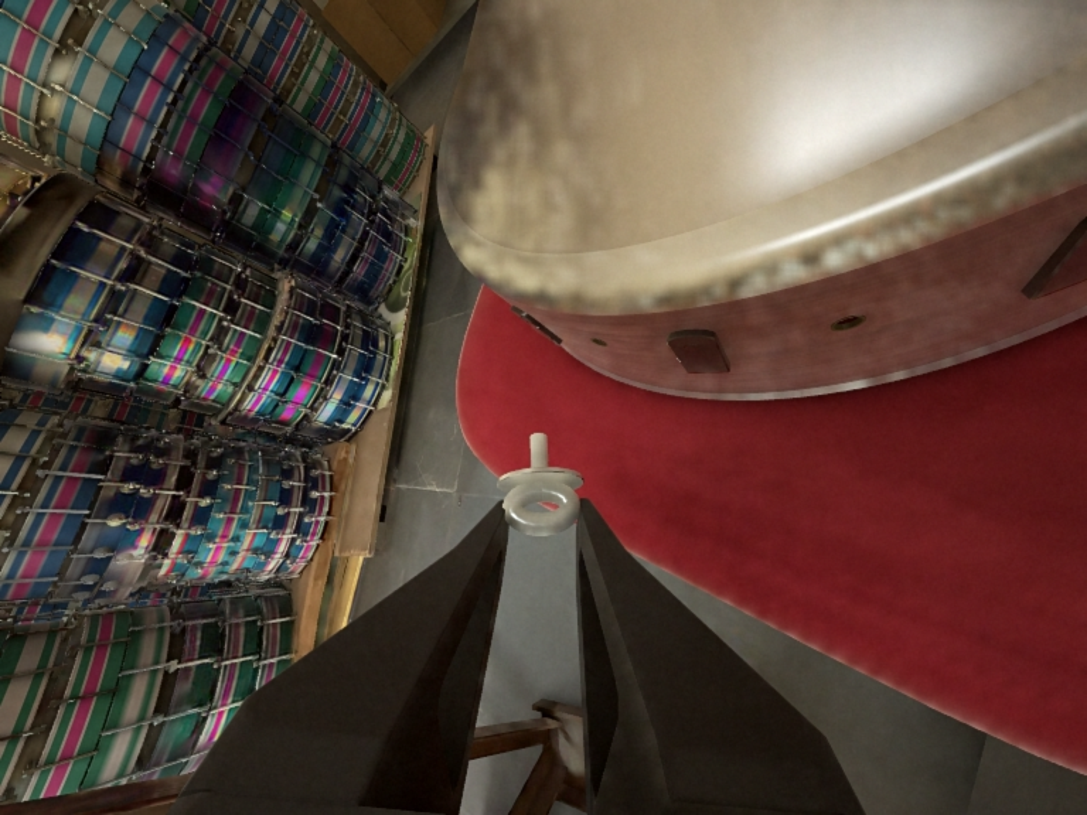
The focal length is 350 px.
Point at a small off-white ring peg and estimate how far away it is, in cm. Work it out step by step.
Position in the image: (520, 488)
Edge pixels: (515, 529), (560, 468)
Apparent span = √((560 − 515)² + (529 − 468)²) = 76 px
True span ≈ 2.3 cm
Depth = focal length × true span / apparent span = 350 × 2.3 / 76 = 10.6 cm
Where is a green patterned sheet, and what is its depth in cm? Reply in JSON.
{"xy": [395, 302], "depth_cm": 125.2}
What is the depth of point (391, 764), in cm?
3.9
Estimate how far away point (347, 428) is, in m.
1.105
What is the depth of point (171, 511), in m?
0.746
